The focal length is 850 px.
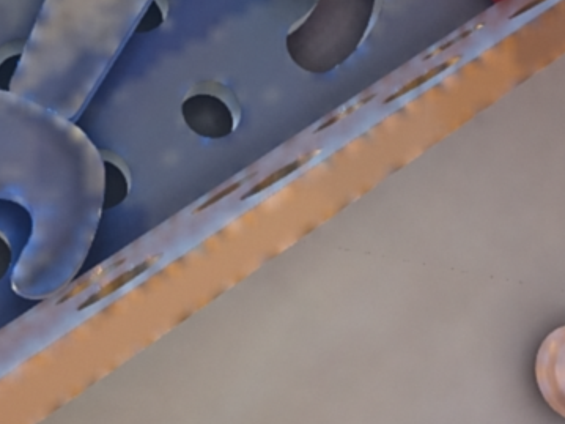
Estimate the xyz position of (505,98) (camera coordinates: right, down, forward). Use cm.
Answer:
(6.8, -3.4, 26.6)

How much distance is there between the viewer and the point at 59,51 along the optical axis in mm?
207

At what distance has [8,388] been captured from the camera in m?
0.115

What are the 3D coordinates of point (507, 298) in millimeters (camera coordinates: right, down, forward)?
(64, 25, 252)

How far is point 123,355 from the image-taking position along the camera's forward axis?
0.121 metres

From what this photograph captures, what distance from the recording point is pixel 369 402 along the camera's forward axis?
23.4 cm

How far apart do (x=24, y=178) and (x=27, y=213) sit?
1.0 cm

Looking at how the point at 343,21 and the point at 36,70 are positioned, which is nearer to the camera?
the point at 36,70

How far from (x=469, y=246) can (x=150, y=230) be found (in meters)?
0.097

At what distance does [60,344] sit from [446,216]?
0.511ft

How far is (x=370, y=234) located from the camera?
0.802 feet

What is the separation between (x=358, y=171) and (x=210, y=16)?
10.6cm

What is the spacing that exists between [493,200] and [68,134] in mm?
127

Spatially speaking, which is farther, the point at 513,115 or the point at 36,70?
the point at 513,115

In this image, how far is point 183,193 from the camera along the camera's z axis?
21.5 cm

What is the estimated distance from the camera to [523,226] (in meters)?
0.258

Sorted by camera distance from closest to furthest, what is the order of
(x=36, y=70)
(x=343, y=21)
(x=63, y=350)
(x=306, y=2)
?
(x=63, y=350), (x=36, y=70), (x=306, y=2), (x=343, y=21)

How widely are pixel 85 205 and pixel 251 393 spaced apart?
68mm

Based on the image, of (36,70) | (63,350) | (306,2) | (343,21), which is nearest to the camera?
(63,350)

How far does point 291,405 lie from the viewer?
8.97 inches

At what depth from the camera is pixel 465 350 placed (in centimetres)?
24.5

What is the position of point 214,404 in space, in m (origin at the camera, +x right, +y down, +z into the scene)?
(-0.018, 0.050, 0.222)
